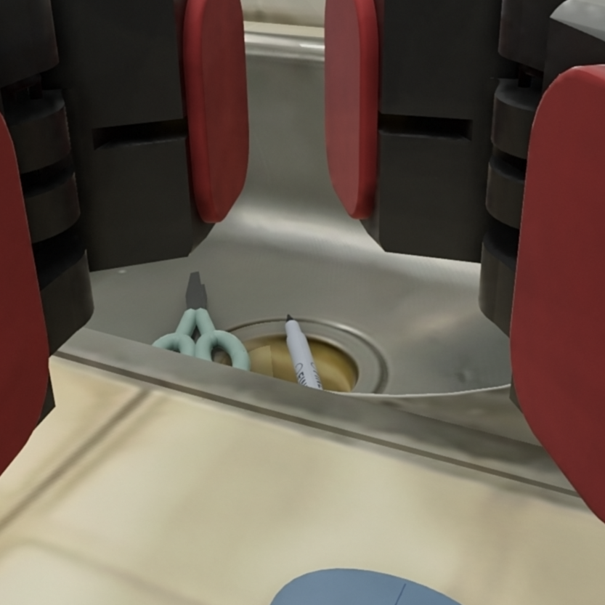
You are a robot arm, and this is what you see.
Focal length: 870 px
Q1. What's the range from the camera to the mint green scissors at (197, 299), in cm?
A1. roughly 56.4cm

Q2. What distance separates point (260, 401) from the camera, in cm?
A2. roughly 23.4cm

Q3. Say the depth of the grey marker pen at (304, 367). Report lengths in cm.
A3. roughly 48.2cm

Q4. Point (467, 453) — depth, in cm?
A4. roughly 21.5cm

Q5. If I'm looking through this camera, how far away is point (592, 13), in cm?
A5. roughly 7.2cm

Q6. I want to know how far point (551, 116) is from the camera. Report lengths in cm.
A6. roughly 7.2cm

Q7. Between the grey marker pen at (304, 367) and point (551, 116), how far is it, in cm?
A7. roughly 41.4cm

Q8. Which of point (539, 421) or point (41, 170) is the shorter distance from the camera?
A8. point (539, 421)

